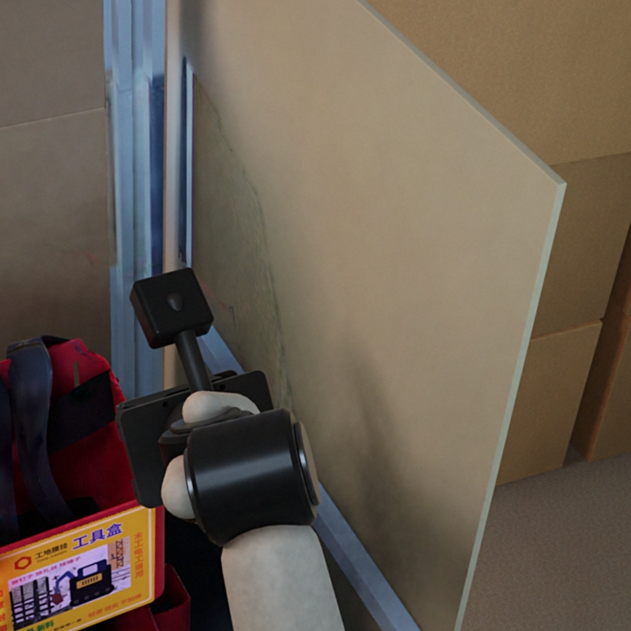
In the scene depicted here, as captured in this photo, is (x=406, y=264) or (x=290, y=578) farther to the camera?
(x=406, y=264)

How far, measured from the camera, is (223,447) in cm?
71.6

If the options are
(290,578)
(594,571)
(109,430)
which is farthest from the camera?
(594,571)

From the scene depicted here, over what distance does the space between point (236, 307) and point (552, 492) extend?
54.60 inches

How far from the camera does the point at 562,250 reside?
2.059 metres

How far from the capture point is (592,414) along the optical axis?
2.392 metres

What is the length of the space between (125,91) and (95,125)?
0.042 m

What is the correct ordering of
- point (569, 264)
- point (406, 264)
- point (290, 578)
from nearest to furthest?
point (290, 578)
point (406, 264)
point (569, 264)

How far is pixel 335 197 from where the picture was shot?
903 millimetres

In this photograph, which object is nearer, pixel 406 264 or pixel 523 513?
pixel 406 264

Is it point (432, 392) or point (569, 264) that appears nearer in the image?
point (432, 392)

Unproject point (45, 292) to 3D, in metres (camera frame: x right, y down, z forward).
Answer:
(-0.222, -0.019, 1.143)

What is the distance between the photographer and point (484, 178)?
0.740 m

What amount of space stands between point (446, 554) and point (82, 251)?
41.8cm

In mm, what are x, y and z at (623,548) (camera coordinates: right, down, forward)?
(510, 385, 2297)

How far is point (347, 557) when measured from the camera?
1001 mm

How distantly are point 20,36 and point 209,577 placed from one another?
0.526 metres

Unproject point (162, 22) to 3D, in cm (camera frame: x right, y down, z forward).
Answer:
(-11.2, -21.4, 101.5)

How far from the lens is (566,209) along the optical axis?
200.3 centimetres

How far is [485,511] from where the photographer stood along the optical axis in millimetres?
843

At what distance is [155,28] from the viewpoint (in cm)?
101.5

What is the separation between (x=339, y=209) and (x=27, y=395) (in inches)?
9.92

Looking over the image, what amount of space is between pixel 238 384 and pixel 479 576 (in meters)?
1.410
